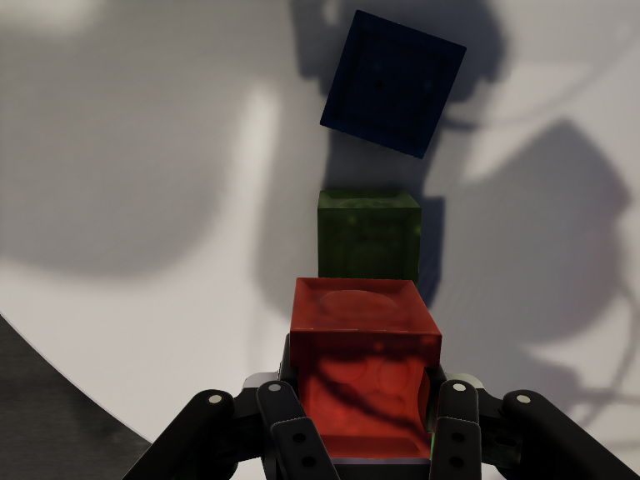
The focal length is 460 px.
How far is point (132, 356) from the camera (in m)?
0.323
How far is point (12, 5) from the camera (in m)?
0.260
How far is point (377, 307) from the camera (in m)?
0.186
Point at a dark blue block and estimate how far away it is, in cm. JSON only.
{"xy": [376, 90], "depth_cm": 22.0}
